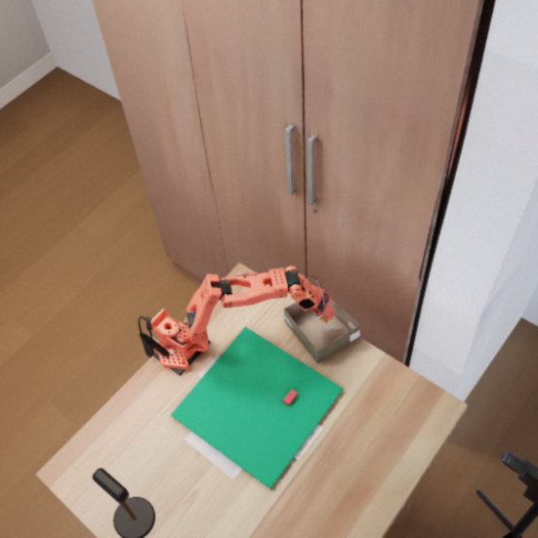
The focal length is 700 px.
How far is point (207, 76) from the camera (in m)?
1.584
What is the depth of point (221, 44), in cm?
147.1
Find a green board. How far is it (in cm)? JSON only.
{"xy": [227, 404], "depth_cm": 144.5}
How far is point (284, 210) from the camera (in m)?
1.762
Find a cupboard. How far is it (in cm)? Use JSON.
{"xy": [168, 127], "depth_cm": 186.5}
